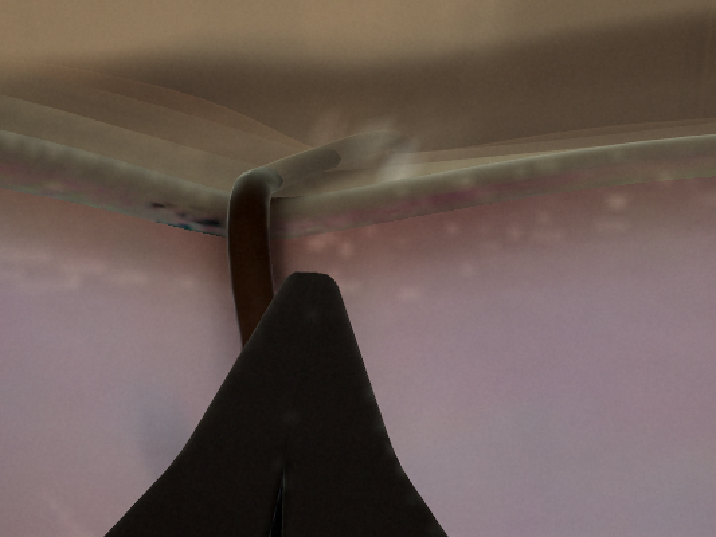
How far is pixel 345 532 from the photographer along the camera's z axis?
2.51 inches

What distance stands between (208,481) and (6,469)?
111 millimetres

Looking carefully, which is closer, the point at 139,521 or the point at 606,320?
the point at 139,521

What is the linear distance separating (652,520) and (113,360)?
87 mm

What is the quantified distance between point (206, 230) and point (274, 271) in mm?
13

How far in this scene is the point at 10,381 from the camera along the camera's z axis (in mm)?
161

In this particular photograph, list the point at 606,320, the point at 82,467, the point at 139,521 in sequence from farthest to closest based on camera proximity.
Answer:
the point at 82,467, the point at 606,320, the point at 139,521

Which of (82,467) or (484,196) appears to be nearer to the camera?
(484,196)

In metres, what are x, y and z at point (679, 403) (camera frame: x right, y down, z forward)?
(0.046, 0.019, 0.148)

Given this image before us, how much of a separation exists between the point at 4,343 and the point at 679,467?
10.4 cm

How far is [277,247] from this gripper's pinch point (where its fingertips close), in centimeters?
4.4

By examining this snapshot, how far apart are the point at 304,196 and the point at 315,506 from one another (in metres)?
0.100

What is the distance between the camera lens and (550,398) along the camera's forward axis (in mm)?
150

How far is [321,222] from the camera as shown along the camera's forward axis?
0.491ft

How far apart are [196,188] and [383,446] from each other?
0.098m

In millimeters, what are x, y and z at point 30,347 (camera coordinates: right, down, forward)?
(-50, 12, 158)

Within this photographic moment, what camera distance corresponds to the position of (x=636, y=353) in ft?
0.474

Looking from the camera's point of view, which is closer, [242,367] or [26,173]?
[242,367]

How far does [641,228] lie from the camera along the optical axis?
13.7 centimetres

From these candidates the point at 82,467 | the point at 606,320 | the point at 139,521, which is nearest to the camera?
the point at 139,521

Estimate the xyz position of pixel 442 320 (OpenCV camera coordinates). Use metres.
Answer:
(0.012, 0.007, 0.145)

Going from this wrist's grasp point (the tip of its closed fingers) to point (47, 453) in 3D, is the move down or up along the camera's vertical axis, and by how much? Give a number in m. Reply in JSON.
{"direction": "down", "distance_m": 0.025}

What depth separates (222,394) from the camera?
0.261 ft

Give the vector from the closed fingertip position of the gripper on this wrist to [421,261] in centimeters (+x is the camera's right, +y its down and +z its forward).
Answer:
(1.3, -0.6, 3.5)

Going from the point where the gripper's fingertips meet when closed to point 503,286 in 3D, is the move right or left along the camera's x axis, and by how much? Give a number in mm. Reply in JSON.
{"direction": "right", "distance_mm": 25}

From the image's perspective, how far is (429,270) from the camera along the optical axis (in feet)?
0.468

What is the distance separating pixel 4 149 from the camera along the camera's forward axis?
0.516 ft
